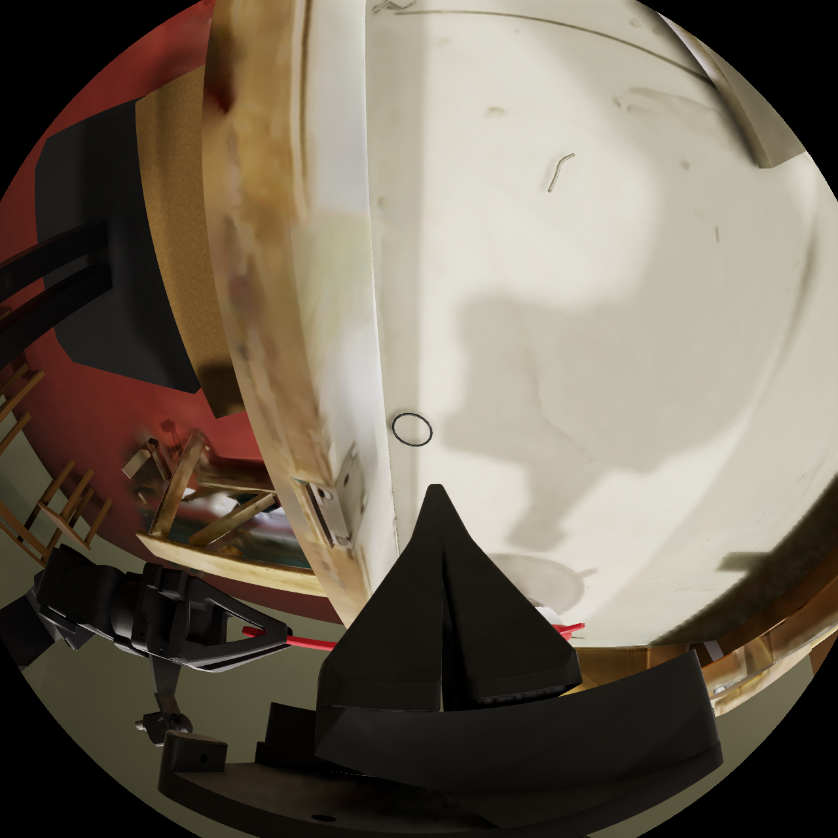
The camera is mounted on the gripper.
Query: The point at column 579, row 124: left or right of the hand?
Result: right
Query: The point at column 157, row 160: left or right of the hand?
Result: left
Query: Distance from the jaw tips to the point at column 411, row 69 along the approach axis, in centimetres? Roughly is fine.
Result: 4 centimetres
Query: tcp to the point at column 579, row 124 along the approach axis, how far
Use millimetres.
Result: 26 millimetres
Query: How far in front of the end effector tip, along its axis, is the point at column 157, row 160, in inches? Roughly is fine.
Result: 8 inches
